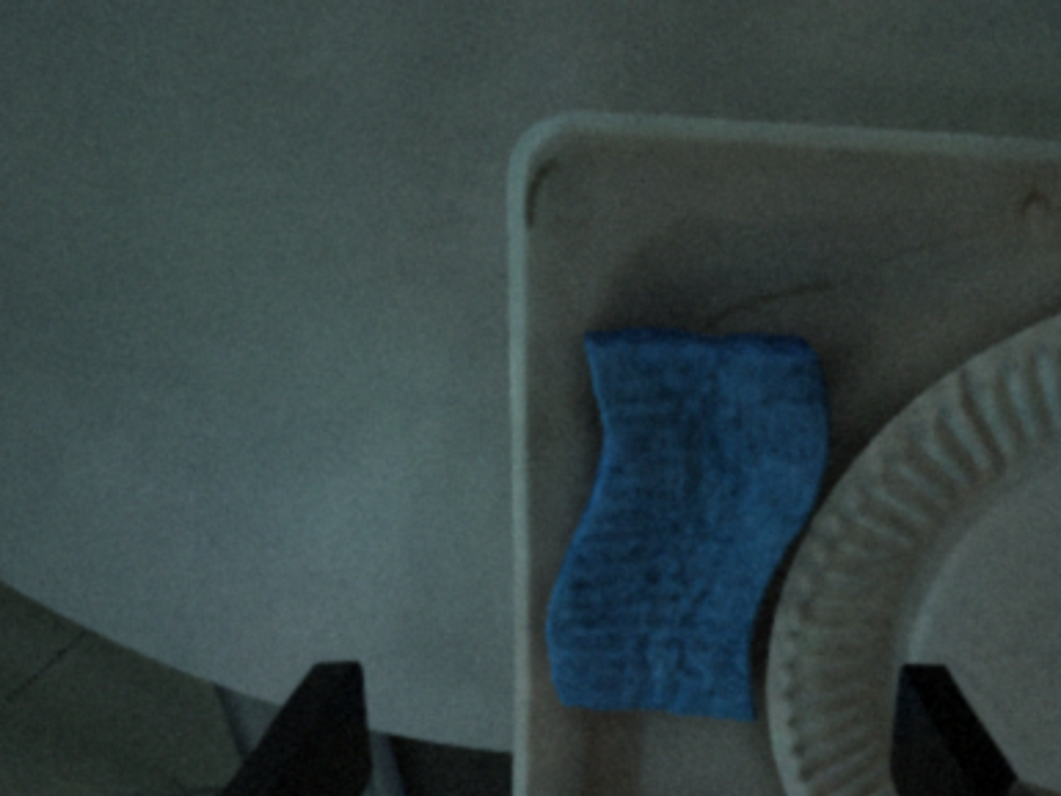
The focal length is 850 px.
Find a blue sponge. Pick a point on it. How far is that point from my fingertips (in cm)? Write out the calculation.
Where the fingertips would meet: pixel (632, 669), depth: about 14.7 cm
Blue sponge: pixel (624, 585), depth: about 23.2 cm
Ahead = object depth - fingertip depth = 23.2 - 14.7 = 8.5 cm
Right of the fingertips: about -0.4 cm
Down from the fingertips: about 0.0 cm
Straight-line distance = sqrt(ahead^2 + right^2 + down^2) = sqrt(8.5^2 + (-0.4)^2 + 0.0^2) = 8.5 cm
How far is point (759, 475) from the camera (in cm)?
22.1
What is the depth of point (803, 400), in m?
0.21
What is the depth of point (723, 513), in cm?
22.5
